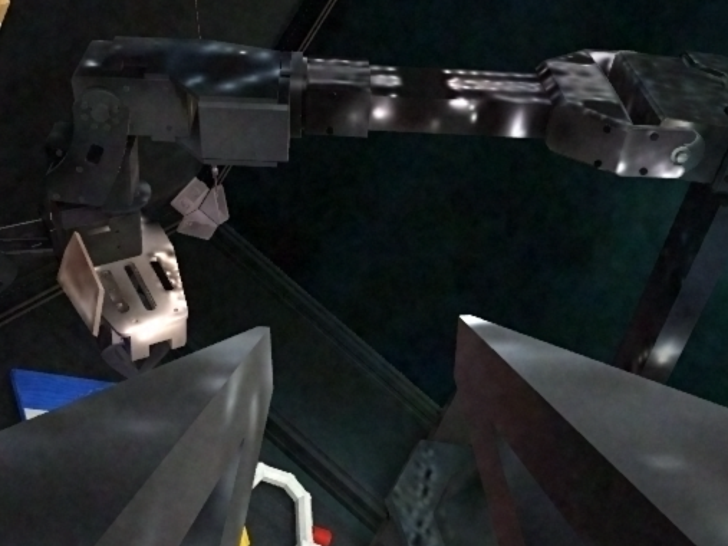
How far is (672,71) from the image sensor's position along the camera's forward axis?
477 mm

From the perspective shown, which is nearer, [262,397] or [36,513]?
[36,513]

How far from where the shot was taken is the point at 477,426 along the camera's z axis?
0.102 meters

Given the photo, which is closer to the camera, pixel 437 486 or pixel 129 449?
pixel 129 449

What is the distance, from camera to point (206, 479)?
0.255 ft

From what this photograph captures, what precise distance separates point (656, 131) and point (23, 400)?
1.415 ft

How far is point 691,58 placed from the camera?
486mm

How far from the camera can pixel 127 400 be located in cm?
7.7

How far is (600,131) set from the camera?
0.428 meters

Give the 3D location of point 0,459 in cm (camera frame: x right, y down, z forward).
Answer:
(-2.7, 1.4, 6.2)

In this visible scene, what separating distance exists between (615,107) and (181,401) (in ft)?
1.305

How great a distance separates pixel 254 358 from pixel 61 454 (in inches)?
1.42

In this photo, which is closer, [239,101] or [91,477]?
[91,477]

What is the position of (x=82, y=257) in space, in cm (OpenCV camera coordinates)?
(-15.9, -0.8, 46.7)

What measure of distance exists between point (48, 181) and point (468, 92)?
234 millimetres

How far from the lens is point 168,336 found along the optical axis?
1.601 feet

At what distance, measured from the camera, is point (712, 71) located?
1.560ft
